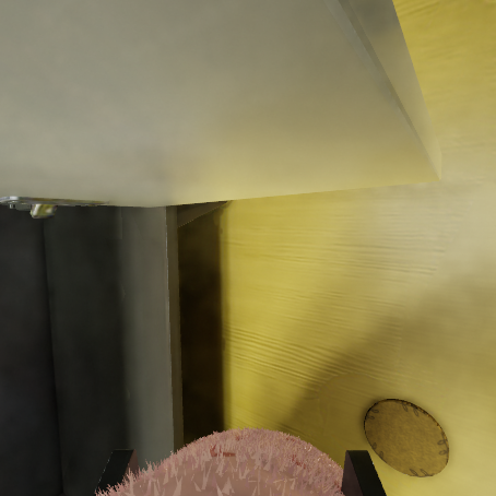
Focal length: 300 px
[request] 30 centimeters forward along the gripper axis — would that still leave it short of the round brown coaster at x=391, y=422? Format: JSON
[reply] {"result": false}
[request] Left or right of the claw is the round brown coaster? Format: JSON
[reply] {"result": "right"}
